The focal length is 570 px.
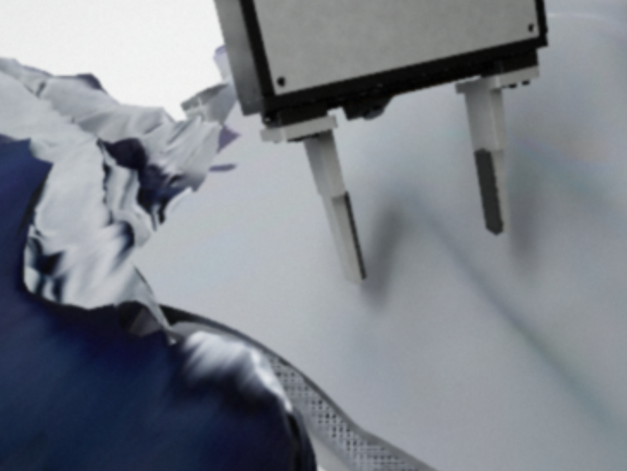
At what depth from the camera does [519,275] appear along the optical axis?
1.141 feet

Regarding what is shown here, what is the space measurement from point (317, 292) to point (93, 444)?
5.25 inches

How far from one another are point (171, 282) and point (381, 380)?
138 millimetres

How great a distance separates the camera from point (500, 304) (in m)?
0.32

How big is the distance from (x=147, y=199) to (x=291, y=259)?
24.2cm

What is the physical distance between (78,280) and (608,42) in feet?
1.62

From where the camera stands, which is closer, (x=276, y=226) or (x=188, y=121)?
(x=276, y=226)

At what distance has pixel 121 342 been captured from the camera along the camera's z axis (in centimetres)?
30.5

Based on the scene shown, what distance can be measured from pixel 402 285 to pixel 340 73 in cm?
12.2

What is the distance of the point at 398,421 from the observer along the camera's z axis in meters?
0.26

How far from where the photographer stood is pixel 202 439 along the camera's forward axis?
0.27 meters

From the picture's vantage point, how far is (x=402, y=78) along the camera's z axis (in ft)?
0.86

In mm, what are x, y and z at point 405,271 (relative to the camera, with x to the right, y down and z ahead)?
(51, 20, 319)

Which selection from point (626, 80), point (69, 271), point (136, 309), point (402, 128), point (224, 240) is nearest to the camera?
point (136, 309)

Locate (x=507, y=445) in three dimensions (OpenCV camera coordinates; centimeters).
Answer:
(8.6, 9.3, 25.5)

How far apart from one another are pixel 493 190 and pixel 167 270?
0.635 ft

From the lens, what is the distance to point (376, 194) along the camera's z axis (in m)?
0.37

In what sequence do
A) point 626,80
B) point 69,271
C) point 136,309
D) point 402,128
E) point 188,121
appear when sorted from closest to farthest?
point 136,309
point 69,271
point 402,128
point 626,80
point 188,121

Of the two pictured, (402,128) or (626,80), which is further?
(626,80)

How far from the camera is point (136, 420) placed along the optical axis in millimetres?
286

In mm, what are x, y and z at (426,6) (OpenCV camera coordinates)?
(52, -105, 261)

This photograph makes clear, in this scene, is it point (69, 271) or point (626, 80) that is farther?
point (626, 80)

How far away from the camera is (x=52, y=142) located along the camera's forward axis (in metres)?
0.53
